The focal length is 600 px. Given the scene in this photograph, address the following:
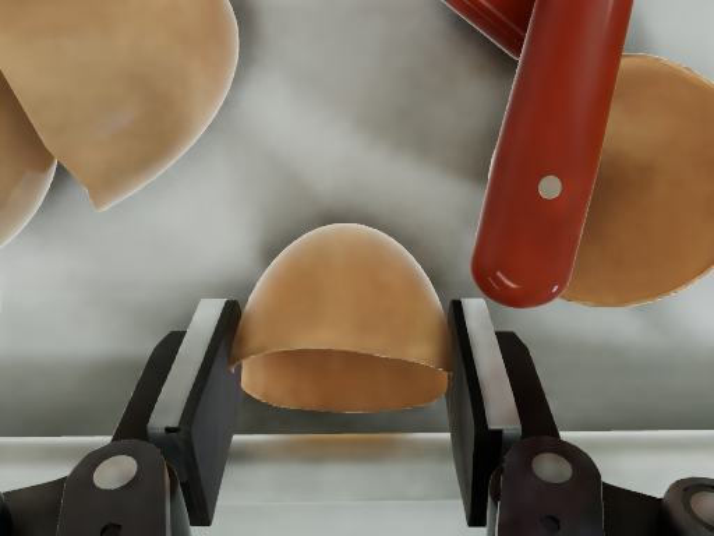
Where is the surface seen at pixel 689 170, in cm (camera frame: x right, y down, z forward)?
(6.4, -1.9, 11.6)

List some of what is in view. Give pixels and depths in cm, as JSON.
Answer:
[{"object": "eggshell", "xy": [329, 298], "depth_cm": 10.0}, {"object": "red handled knife", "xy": [548, 78], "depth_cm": 9.3}]

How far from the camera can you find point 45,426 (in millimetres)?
151

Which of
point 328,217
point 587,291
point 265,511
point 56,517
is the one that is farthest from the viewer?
point 265,511

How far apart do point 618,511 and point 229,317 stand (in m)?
0.069

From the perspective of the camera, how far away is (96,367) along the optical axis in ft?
0.480

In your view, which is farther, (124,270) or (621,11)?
(124,270)

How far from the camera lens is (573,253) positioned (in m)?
0.100

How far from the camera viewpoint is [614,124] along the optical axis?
12.4cm

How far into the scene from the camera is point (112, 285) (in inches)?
5.48

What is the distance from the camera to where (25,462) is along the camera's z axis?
0.118 meters

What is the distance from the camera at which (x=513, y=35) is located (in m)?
0.116

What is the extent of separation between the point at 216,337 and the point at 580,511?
62mm

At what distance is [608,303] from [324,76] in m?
0.072

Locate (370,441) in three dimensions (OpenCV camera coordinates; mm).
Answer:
(3, 36, 124)

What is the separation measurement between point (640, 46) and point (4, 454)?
154 millimetres

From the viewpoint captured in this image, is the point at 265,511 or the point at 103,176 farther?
the point at 265,511

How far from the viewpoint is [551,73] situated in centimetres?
9.3
